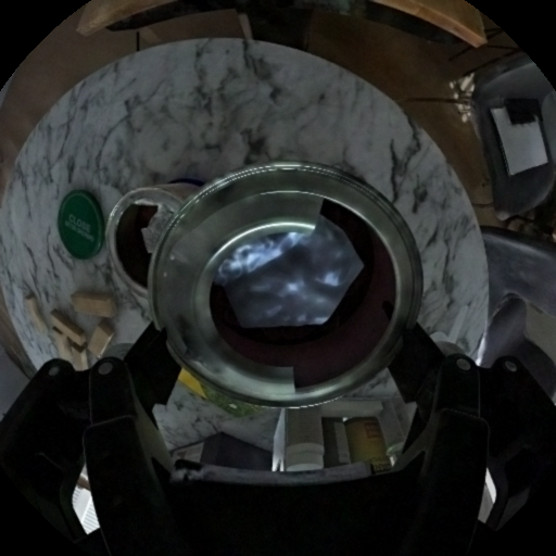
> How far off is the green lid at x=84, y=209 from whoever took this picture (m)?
0.188 meters
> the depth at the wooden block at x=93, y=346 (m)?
0.258 meters
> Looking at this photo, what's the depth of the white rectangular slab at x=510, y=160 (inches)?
13.9 inches
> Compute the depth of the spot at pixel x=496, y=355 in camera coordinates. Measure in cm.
68.0 centimeters
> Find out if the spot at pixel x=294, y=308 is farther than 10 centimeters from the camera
No
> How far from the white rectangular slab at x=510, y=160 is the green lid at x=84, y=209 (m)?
0.938 meters
